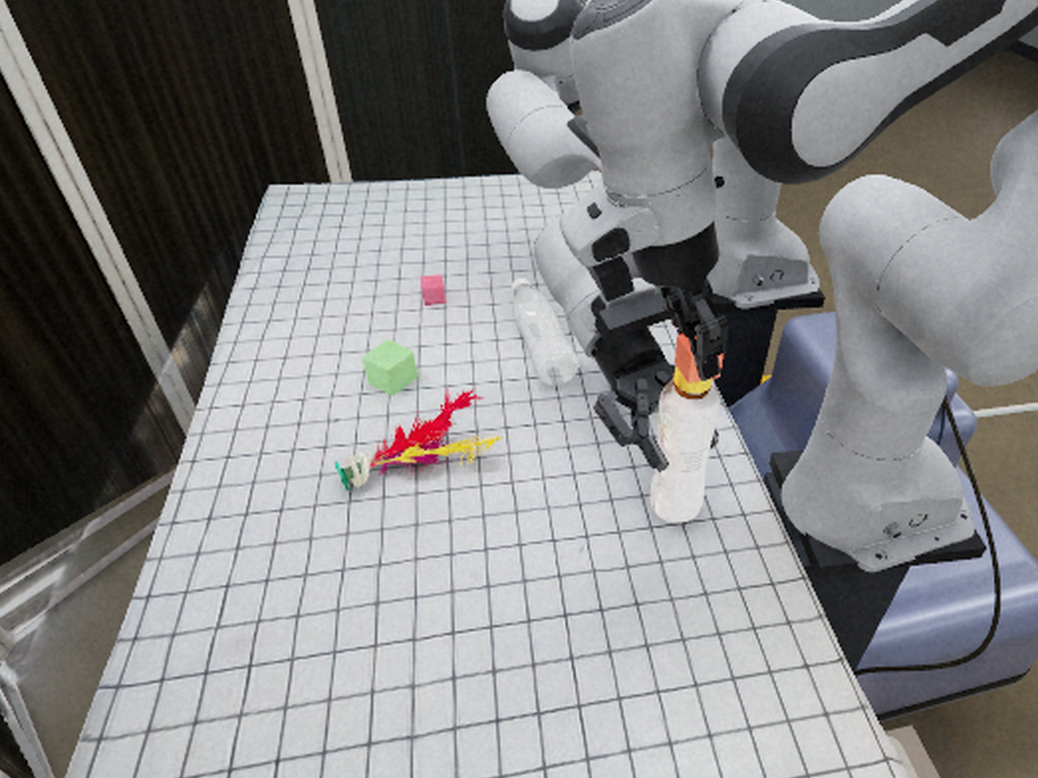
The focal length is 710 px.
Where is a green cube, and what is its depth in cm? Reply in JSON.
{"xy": [393, 368], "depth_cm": 95.6}
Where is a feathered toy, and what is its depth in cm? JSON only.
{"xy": [431, 431], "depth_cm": 88.4}
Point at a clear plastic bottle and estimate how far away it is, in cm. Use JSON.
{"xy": [542, 330], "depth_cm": 101.4}
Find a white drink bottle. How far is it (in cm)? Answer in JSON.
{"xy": [683, 493], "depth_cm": 79.8}
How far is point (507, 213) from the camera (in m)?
1.392
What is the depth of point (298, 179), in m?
1.730
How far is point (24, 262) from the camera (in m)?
1.231
